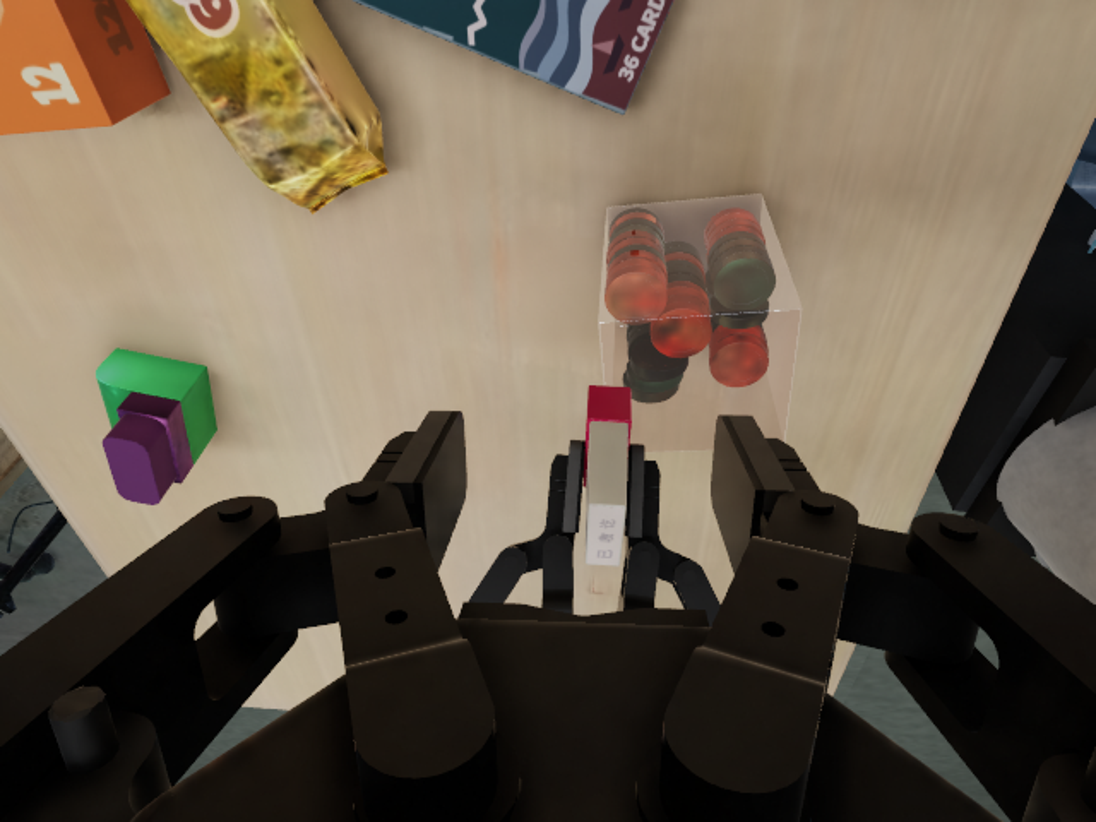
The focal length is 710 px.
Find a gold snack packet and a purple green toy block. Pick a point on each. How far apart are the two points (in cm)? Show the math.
Gold snack packet: at (262, 72), depth ~ 31.5 cm
Purple green toy block: at (154, 449), depth ~ 44.4 cm
Gap in the image plane ~ 21.1 cm
Depth gap = 44.4 - 31.5 = 12.9 cm
Total distance = sqrt(gap in the image plane**2 + depth gap**2) = sqrt(21.1**2 + 12.9**2) = 24.7 cm
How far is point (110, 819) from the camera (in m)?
0.069
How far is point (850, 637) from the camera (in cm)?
10.9
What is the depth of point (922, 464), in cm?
49.0
